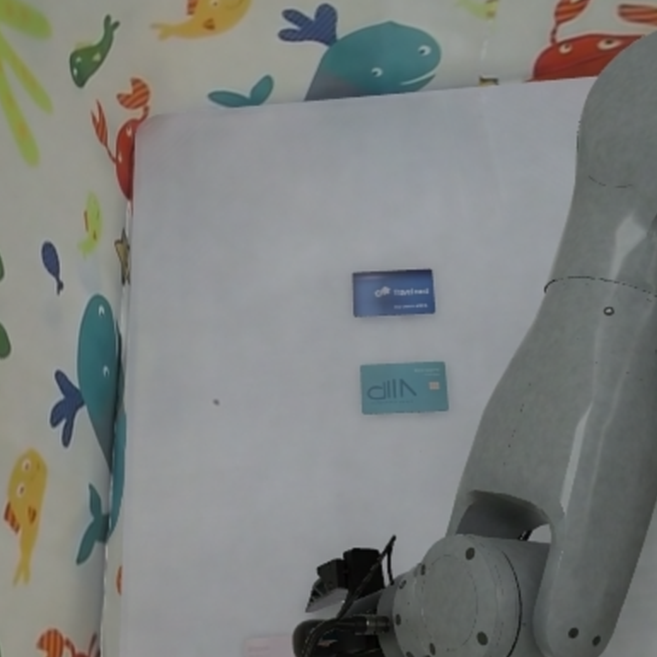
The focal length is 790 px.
In this image, the depth of the teal card at pixel (x=383, y=384) is roughly 0.792 meters.
Straight-line distance, the teal card at pixel (x=383, y=384) to the blue card at pixel (x=398, y=297): 0.101 meters.
Straight-line distance, pixel (x=413, y=540) to pixel (x=272, y=444): 0.165 meters.
The real-world distance between pixel (x=652, y=338) and pixel (x=210, y=546) is approximately 0.448 meters.
